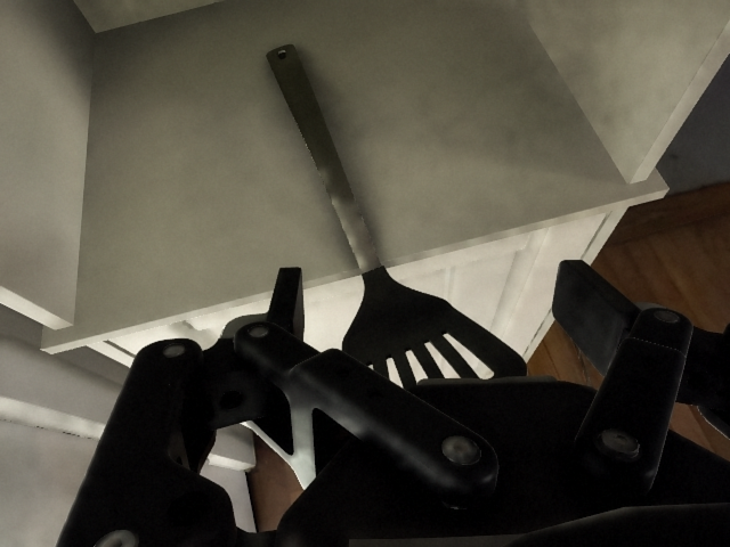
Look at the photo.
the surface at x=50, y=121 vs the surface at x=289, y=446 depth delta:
8.2in
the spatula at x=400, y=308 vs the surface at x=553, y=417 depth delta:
7.3in
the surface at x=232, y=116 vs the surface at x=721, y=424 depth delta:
9.3in
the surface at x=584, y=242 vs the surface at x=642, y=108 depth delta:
3.5in
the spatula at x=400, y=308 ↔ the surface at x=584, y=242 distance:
6.4in
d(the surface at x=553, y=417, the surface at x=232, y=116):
13.0in
